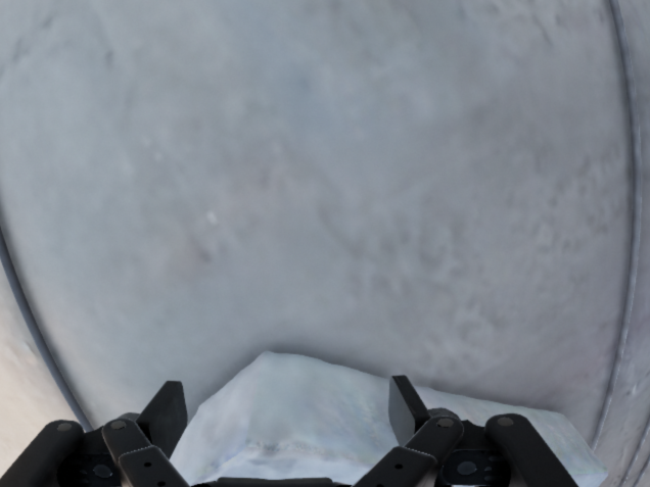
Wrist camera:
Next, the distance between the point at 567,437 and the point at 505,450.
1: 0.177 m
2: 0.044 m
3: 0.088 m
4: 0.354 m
1
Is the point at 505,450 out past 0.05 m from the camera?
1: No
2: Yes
2
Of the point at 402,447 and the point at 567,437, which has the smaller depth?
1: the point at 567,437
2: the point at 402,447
2
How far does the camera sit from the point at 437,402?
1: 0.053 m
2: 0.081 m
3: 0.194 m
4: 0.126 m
3
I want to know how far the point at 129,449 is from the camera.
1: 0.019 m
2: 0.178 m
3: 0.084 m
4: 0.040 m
3
